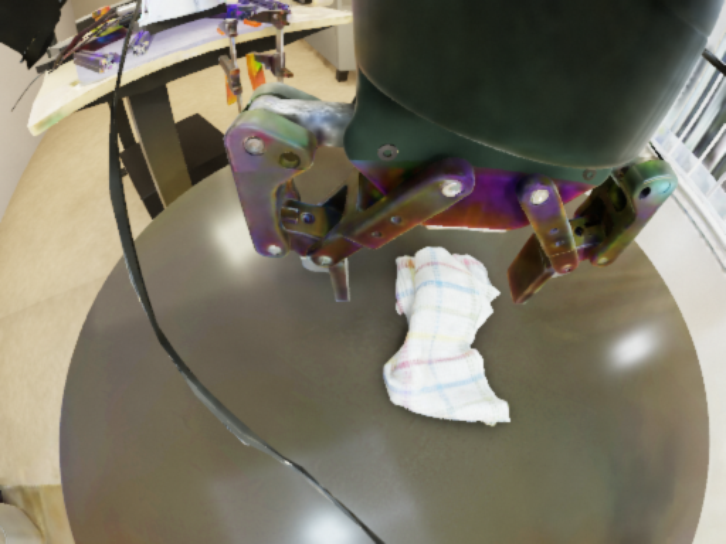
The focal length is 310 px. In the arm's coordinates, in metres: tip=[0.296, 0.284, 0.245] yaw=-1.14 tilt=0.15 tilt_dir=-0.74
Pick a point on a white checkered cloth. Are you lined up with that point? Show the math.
White checkered cloth: at (436, 293)
Spot straight below the gripper: (381, 371)
Gap right in the picture ≈ 0.051 m
Gap up in the picture ≈ 0.076 m
Picture right, in the arm's axes = (cos(yaw), sin(yaw)) = (cos(-1.14), sin(-1.14)) = (0.418, -0.909)
Picture up, in the arm's axes = (-sin(yaw), cos(yaw)) = (0.909, 0.418)
Move = gap right * picture right + gap up * picture up = 0.051 * (0.418, -0.909) + 0.076 * (0.909, 0.418) = (0.090, -0.015) m
Goal = tip + move = (0.296, 0.284) + (0.090, -0.015) = (0.386, 0.269) m
Distance to move = sqrt(0.090^2 + (-0.015)^2) = 0.091 m
Lined up (within 0.02 m)? 0.091 >= 0.02, so no
